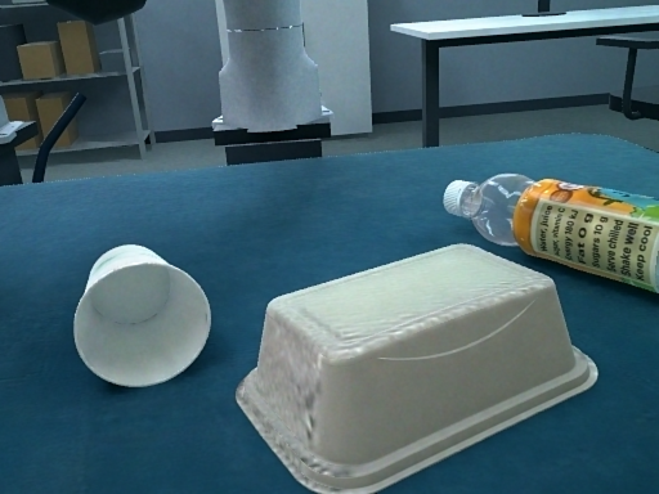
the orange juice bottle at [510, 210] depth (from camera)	49.3 centimetres
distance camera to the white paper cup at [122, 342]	41.6 centimetres
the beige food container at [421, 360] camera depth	30.3 centimetres
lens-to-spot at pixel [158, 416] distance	34.7 centimetres
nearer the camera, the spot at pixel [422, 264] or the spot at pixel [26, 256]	the spot at pixel [422, 264]
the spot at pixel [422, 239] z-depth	55.9 centimetres
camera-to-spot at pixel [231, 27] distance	93.9 centimetres
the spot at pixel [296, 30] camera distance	94.6 centimetres
